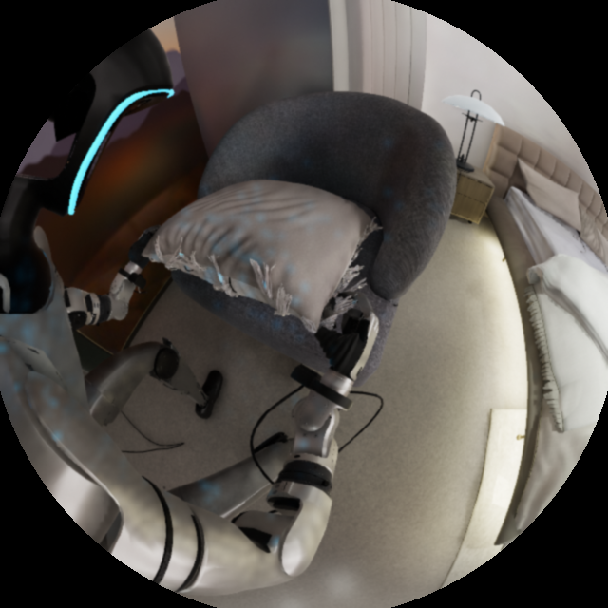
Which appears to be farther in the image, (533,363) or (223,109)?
(223,109)

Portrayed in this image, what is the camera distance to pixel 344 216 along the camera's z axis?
37.1 centimetres

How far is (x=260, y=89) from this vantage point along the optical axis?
64.0 centimetres

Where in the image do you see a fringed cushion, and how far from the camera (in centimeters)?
(275, 232), 30.3 centimeters

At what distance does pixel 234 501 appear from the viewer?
0.681 feet

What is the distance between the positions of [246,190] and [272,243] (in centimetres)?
19.2

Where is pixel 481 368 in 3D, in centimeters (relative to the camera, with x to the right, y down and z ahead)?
(79.5, 28.8, 72.0)

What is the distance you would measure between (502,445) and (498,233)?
1.259 meters

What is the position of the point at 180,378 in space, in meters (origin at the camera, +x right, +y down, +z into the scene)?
(-0.354, 0.213, 0.529)

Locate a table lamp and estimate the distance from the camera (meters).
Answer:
(462,165), 1.031 meters

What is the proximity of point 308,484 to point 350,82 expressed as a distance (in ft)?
4.711

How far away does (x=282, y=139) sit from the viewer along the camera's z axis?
1.990 ft

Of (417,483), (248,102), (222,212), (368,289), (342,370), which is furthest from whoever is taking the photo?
(248,102)

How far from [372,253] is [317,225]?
0.276 metres

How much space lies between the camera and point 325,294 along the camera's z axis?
29.5 centimetres

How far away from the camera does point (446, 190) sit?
1.038 feet

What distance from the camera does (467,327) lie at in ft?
2.750

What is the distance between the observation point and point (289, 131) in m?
0.597

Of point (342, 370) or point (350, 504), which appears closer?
point (342, 370)
